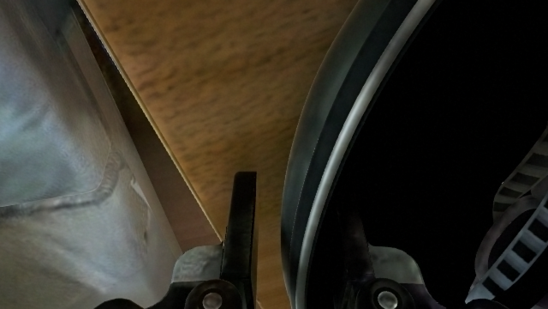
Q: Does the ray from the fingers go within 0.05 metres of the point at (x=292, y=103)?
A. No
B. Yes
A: B. Yes
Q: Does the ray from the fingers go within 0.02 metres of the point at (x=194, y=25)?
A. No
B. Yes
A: A. No
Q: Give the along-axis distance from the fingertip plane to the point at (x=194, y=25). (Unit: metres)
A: 0.006 metres
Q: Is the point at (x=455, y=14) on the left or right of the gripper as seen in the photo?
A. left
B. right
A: B. right
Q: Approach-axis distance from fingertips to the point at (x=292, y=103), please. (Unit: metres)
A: 0.011 metres
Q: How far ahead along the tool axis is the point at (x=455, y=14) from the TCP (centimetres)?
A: 1.1 centimetres
